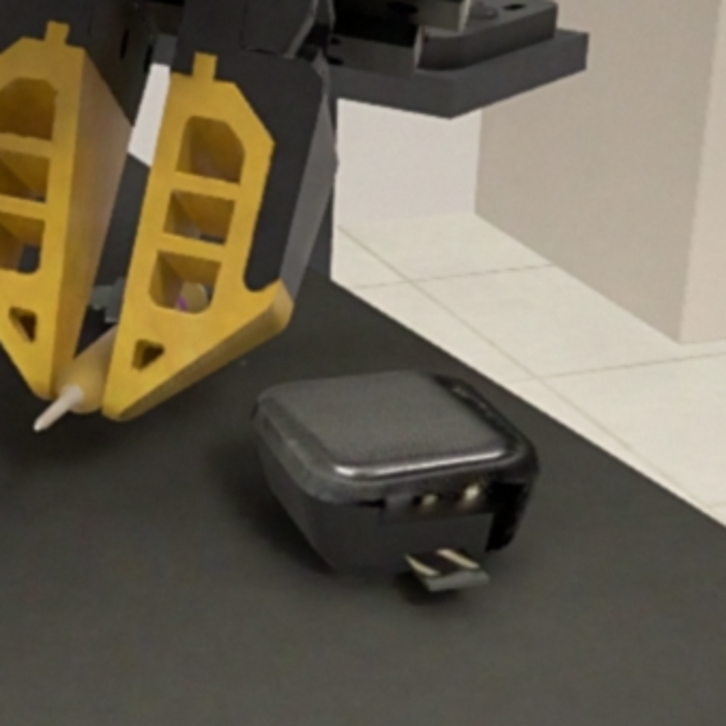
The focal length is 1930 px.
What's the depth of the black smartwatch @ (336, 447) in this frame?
About 0.324 m
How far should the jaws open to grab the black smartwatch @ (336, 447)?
About 0.047 m
